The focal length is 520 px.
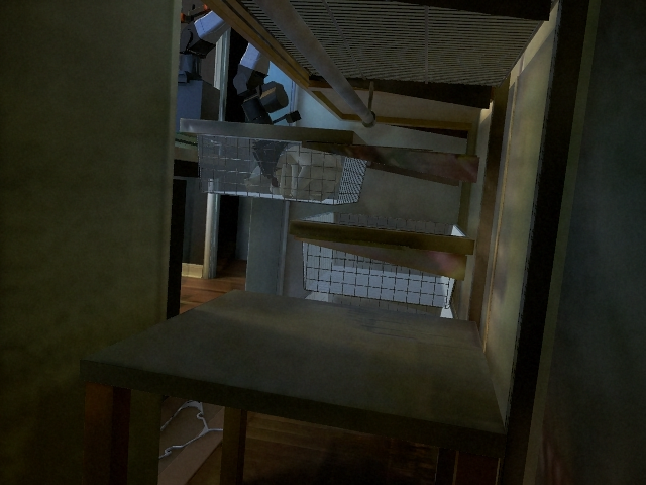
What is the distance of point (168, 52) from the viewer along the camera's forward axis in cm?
98.6

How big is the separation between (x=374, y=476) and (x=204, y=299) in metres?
2.062

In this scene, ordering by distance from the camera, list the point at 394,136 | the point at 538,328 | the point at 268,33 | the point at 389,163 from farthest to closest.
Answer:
the point at 394,136, the point at 389,163, the point at 268,33, the point at 538,328

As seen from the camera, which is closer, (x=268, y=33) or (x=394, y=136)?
(x=268, y=33)

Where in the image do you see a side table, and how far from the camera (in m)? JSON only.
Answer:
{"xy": [431, 383], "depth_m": 0.747}

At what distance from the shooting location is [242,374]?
720 mm

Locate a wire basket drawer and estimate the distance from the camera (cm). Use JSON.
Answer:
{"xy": [241, 148], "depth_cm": 131.9}

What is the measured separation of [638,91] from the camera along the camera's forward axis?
38.2 cm

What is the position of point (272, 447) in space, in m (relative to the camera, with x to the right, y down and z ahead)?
(-0.149, 0.599, 1.520)

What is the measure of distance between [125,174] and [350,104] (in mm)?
409

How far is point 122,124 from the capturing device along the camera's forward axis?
0.864 metres

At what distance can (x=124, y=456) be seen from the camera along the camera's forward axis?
76.3 cm

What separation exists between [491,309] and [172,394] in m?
0.637

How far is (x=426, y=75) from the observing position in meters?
1.079

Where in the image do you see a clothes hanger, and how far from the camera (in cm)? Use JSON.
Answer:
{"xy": [202, 433], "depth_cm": 152.9}

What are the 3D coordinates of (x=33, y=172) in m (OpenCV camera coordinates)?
(-0.378, -0.092, 0.679)

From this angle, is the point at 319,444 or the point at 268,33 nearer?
the point at 268,33

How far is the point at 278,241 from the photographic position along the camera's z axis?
6.196ft

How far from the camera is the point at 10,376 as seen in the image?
672mm

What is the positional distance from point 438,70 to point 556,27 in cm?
48.6
